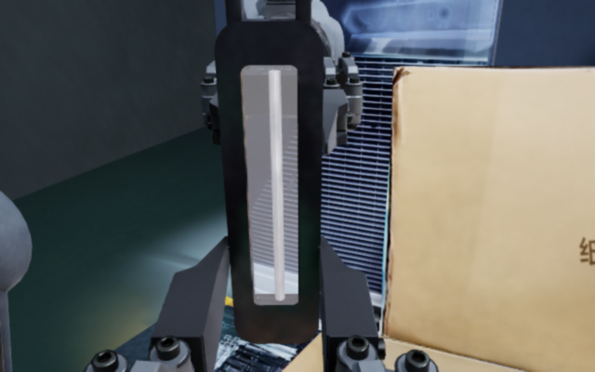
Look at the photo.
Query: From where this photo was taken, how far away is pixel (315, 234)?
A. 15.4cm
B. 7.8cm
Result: A. 15.4cm
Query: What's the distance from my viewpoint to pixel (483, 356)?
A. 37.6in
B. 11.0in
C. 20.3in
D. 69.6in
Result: C. 20.3in
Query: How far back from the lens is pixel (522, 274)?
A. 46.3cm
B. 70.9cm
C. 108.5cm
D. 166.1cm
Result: A. 46.3cm
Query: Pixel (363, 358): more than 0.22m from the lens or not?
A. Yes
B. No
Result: B. No
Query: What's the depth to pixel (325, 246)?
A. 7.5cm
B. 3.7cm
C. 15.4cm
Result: C. 15.4cm
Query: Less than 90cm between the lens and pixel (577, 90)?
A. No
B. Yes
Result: B. Yes
